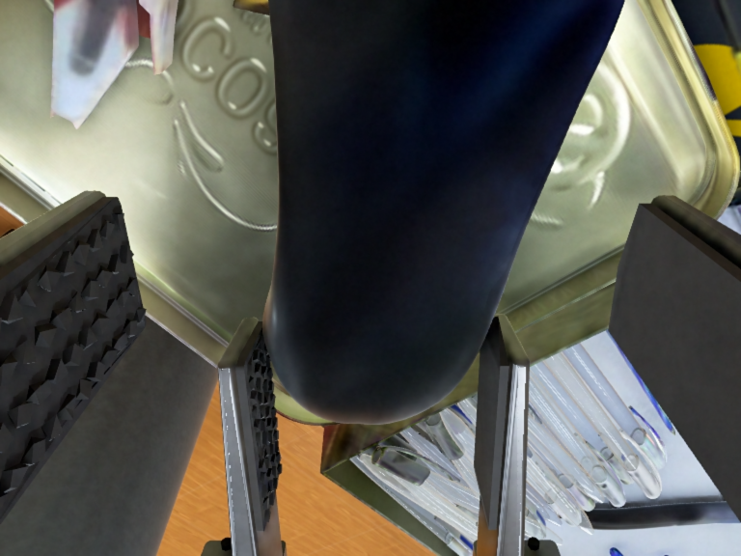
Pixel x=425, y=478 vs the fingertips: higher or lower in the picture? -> Lower.
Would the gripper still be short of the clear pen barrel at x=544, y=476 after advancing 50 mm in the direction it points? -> Yes.
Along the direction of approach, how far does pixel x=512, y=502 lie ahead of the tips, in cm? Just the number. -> 1.1
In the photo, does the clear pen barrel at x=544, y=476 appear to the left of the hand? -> No.
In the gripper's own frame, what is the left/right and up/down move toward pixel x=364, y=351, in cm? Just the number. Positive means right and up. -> [-0.2, -2.3]
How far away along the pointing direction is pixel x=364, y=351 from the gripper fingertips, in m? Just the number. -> 0.008
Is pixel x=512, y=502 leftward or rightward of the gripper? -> right
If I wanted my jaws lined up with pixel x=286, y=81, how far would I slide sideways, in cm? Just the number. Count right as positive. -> -1.5
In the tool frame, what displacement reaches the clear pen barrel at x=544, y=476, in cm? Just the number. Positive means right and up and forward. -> [8.5, -17.4, 11.5]
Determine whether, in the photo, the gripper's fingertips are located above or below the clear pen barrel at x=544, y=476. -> Above.
